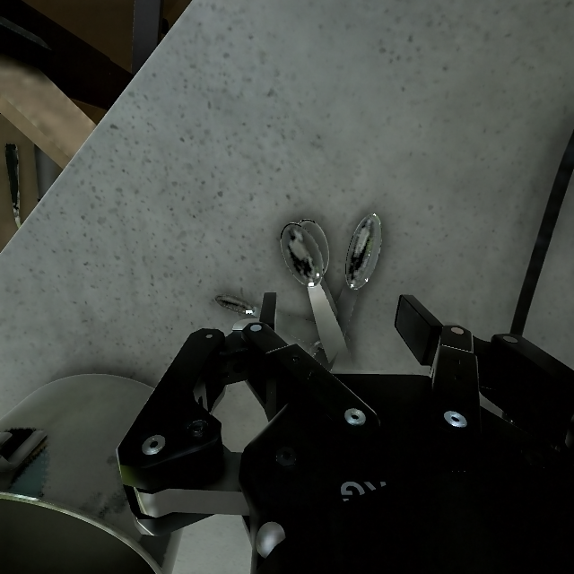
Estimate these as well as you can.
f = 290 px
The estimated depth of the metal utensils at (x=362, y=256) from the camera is 197 mm.
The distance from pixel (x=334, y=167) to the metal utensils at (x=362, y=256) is 61 mm.
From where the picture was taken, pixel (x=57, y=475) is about 153 mm away.
